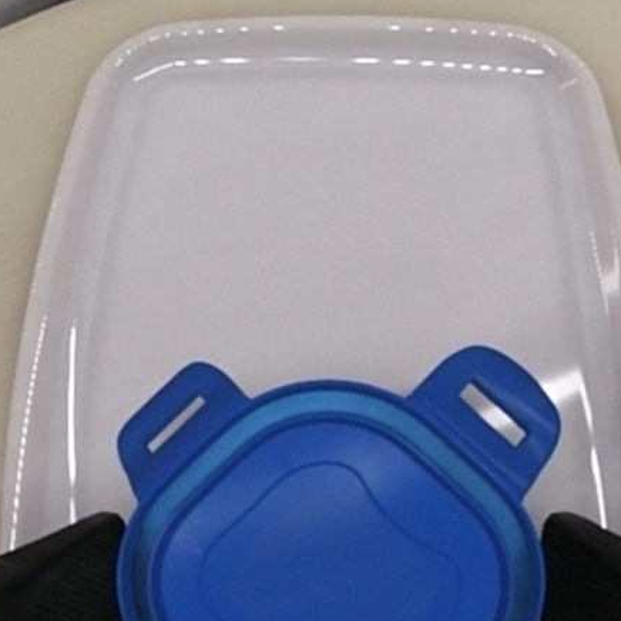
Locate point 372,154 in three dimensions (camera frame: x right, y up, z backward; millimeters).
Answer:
(20, 52, -175)

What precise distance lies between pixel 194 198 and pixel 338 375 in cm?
7.5

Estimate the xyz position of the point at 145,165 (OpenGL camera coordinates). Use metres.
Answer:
(-0.058, 0.050, -0.180)

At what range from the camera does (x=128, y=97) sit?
7.44 inches

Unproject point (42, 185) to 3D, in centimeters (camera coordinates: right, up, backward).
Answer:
(-10.2, 4.6, -18.5)

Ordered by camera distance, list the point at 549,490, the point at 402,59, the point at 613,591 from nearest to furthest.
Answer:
1. the point at 613,591
2. the point at 549,490
3. the point at 402,59

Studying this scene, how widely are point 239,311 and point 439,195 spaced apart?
0.073 meters

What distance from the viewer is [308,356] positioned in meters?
0.156

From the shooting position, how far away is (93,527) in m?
0.096

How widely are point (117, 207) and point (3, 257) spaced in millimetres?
49

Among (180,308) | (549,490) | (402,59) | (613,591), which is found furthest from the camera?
(402,59)

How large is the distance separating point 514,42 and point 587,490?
0.160m

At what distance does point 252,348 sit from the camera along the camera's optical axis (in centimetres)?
15.8

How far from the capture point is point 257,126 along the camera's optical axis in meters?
0.182

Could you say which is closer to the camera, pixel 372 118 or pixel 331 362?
pixel 331 362

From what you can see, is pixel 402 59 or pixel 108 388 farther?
pixel 402 59

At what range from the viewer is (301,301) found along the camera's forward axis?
0.161 metres

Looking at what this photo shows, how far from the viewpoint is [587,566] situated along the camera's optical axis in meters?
0.079

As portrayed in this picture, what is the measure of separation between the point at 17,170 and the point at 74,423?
0.342ft

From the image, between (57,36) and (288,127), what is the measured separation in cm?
13.0

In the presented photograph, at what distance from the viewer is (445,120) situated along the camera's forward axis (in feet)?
0.584

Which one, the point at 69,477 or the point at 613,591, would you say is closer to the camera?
the point at 613,591

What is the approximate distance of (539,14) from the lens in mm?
197
